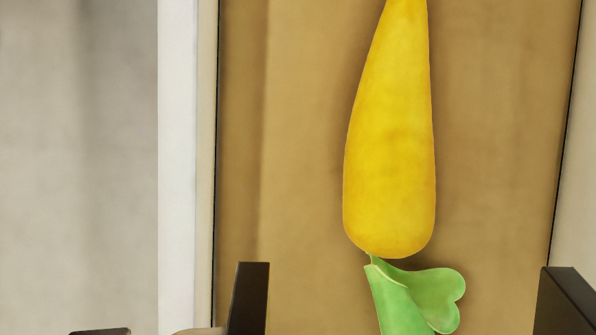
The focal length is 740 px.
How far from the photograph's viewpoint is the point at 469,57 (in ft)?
0.993

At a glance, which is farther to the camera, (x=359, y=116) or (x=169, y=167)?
(x=359, y=116)

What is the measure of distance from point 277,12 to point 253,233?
93 millimetres

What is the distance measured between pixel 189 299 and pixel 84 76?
23.18 inches

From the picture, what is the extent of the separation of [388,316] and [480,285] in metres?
0.065

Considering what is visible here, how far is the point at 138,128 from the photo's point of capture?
0.799m

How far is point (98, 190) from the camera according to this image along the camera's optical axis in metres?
0.817

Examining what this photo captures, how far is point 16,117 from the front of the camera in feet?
2.606

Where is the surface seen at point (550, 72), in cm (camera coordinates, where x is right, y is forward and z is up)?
(10.7, 31.4, 4.0)

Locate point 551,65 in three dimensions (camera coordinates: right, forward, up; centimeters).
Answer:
(10.7, 31.3, 4.3)

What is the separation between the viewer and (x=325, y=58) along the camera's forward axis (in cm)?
29.4

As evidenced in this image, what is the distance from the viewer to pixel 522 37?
30.6 cm

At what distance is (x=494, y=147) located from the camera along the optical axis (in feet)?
1.035

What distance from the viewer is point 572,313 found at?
0.475 feet

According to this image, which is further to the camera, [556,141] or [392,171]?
[556,141]

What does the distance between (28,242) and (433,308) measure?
2.113ft

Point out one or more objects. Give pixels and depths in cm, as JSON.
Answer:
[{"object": "carrot", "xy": [388, 207], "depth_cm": 27.1}]
